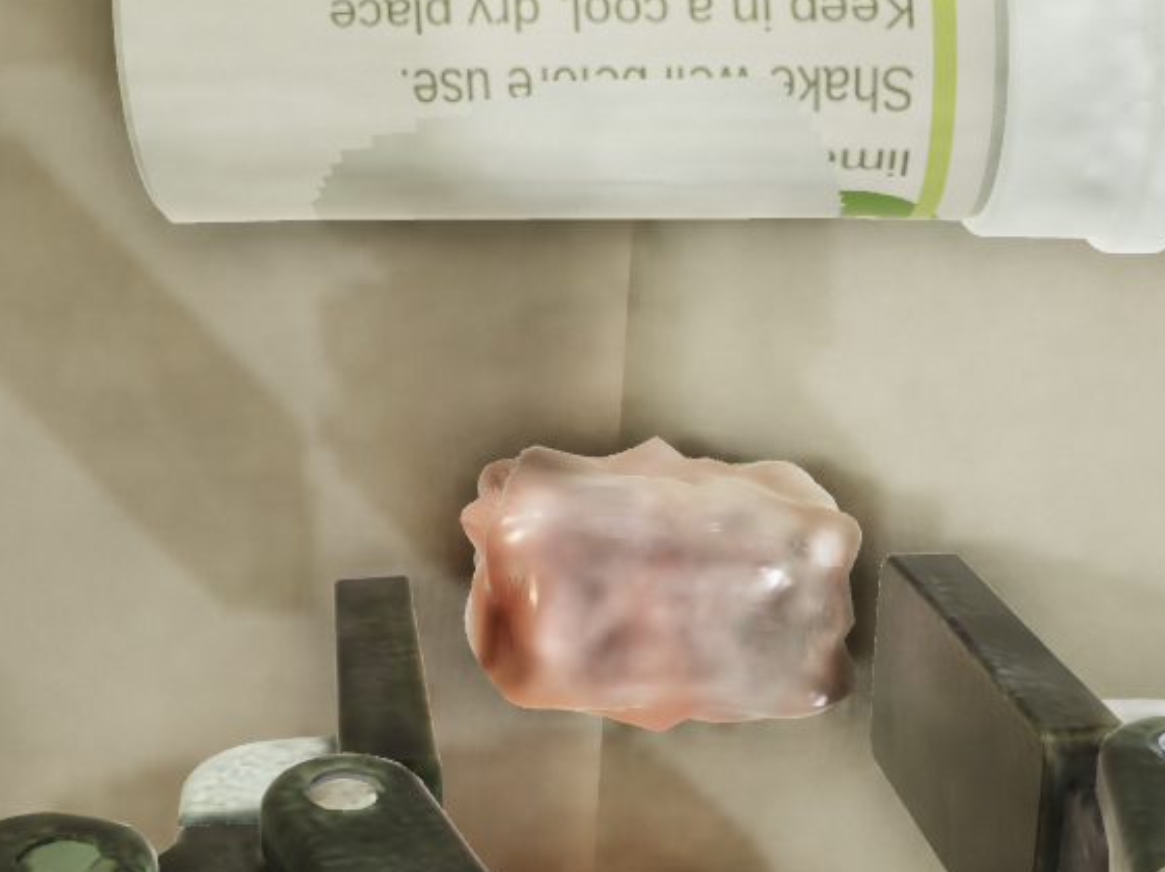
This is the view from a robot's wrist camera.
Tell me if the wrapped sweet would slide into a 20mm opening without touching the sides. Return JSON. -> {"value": false}
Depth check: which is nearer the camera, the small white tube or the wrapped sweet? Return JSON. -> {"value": "small white tube"}
